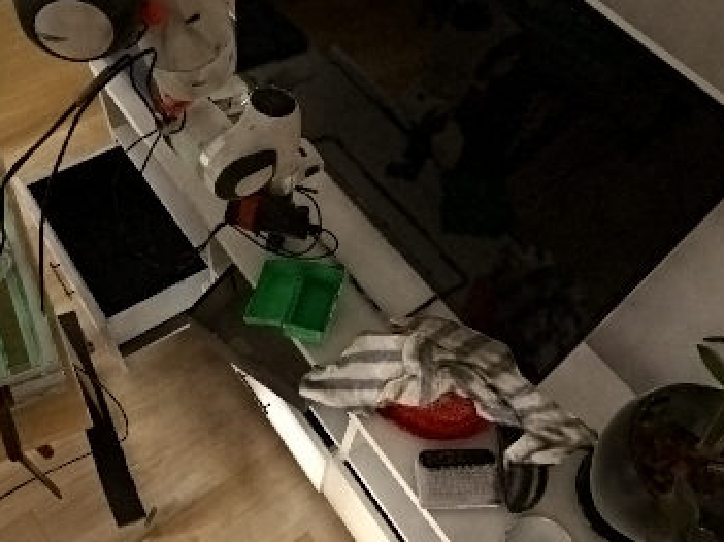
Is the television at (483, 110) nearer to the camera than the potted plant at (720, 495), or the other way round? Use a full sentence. The nearer to the camera, of the potted plant at (720, 495) and the television at (483, 110), is the potted plant.
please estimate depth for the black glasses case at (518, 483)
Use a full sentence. Seen from the camera, the black glasses case at (518, 483) lies at a depth of 99.8 cm.
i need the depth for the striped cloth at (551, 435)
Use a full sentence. Along the camera's viewing axis, the striped cloth at (551, 435) is 101.6 cm out.
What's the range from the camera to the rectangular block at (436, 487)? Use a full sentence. From the look of it, the rectangular block at (436, 487) is 102.9 cm from the camera.
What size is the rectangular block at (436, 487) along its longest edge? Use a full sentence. A ruler laid along the rectangular block at (436, 487) would read about 13.5 cm.
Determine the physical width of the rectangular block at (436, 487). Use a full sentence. The rectangular block at (436, 487) is roughly 9.3 cm across.
